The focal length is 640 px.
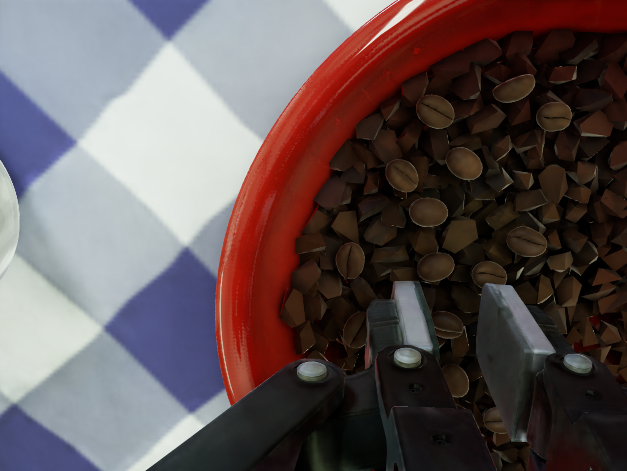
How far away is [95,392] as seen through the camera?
8.43 inches

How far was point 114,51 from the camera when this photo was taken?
181 mm

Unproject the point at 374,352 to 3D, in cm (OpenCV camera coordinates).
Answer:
(1.3, 2.4, 13.4)

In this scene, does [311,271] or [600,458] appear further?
[311,271]

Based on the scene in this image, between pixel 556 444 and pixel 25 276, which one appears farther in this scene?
pixel 25 276

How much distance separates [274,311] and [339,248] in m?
0.025

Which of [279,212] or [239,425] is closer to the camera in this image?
[239,425]

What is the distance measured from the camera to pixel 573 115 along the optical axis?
0.549 ft

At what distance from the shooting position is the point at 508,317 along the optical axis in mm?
141

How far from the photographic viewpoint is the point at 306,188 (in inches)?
6.34

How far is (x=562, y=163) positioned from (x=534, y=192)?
11 millimetres

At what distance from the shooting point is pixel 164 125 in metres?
0.187

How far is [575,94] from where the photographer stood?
0.162m

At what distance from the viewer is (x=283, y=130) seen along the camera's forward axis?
0.427 ft

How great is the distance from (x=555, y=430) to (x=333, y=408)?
3.9 centimetres

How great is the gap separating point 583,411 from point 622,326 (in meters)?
0.098

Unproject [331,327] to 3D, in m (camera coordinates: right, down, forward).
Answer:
(0.005, 0.026, 0.181)
